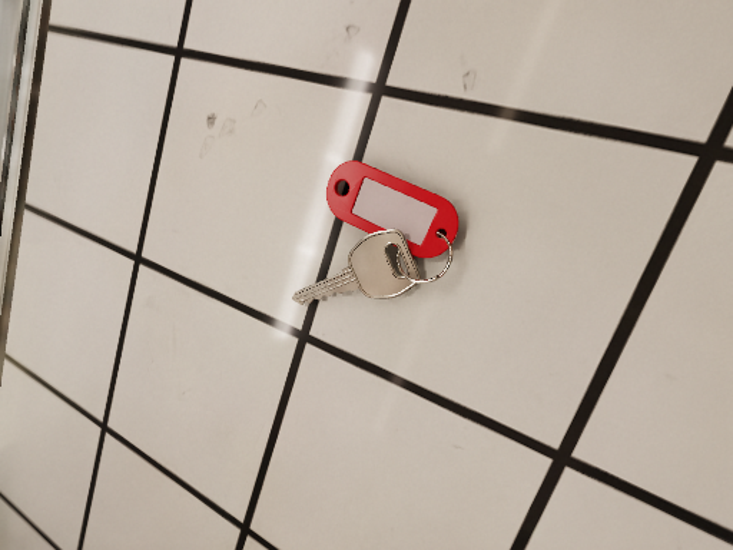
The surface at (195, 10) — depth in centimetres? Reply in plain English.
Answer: Maybe 13.1 centimetres.
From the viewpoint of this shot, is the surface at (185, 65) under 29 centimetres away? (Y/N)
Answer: Y
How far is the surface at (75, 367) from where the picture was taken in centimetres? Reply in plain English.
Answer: Looks like 17.1 centimetres.
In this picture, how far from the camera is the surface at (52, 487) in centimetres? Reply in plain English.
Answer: 18.4 centimetres, roughly.
